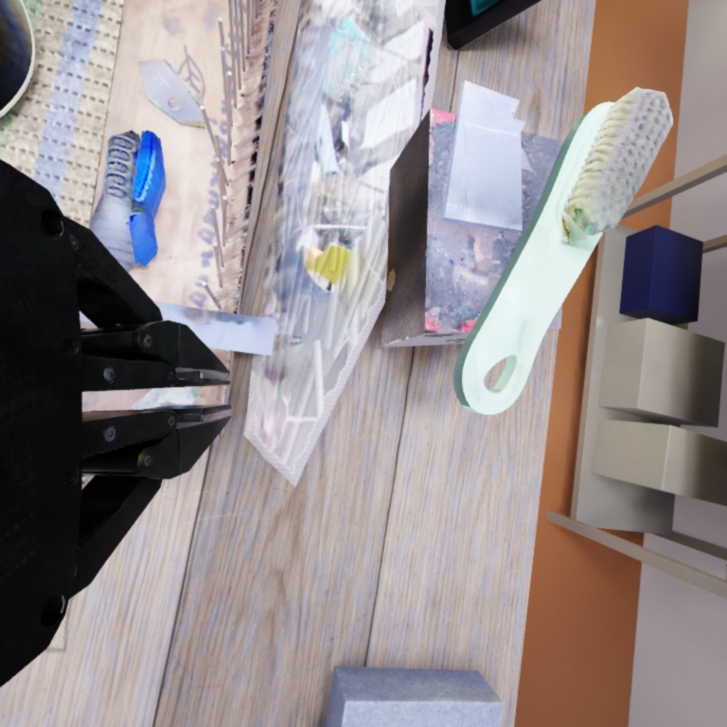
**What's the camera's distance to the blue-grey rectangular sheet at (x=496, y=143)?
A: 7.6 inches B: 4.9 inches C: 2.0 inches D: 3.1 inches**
A: 7.6 inches

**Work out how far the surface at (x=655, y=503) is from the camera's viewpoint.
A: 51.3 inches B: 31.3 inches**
A: 51.3 inches

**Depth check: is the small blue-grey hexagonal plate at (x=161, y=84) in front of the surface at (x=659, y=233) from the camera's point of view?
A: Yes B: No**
A: Yes

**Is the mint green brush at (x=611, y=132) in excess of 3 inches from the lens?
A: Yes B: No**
A: Yes

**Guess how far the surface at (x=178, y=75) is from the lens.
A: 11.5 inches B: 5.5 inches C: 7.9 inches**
C: 7.9 inches

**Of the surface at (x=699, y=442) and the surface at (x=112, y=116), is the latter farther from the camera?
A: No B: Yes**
A: No

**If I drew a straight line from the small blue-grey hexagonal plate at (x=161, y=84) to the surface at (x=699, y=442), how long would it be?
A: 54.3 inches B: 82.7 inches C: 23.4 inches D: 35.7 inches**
A: 54.3 inches

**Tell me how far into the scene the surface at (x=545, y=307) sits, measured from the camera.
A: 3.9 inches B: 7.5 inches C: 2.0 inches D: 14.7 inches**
B: 7.5 inches

